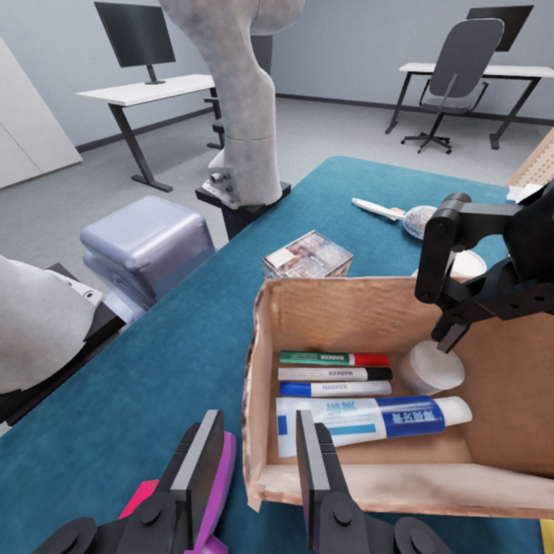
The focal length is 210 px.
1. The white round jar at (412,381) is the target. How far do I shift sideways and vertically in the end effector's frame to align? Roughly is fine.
right: 17 cm, down: 7 cm
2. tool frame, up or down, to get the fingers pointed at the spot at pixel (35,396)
down
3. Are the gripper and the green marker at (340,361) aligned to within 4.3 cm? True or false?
false
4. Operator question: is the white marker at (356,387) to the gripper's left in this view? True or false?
false
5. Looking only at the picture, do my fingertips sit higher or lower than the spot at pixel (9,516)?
higher
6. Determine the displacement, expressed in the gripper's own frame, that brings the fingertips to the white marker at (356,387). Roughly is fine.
right: 10 cm, down: 7 cm, forward: 15 cm
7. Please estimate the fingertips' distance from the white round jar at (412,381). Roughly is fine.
approximately 24 cm
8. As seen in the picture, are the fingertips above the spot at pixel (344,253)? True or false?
false
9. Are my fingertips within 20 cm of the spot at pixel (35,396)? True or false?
false
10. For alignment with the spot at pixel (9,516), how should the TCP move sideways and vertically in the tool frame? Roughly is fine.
left: 25 cm, down: 16 cm
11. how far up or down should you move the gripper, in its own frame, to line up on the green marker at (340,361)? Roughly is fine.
down: 5 cm
